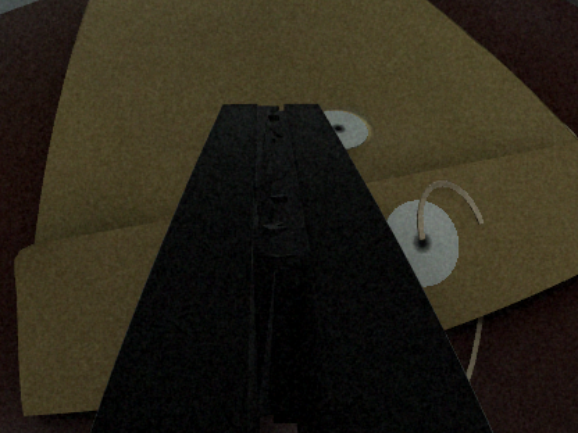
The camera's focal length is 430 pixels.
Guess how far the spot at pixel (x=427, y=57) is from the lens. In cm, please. around 20.8 cm
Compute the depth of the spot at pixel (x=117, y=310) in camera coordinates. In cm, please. around 10.2 cm
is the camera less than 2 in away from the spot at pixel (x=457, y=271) no
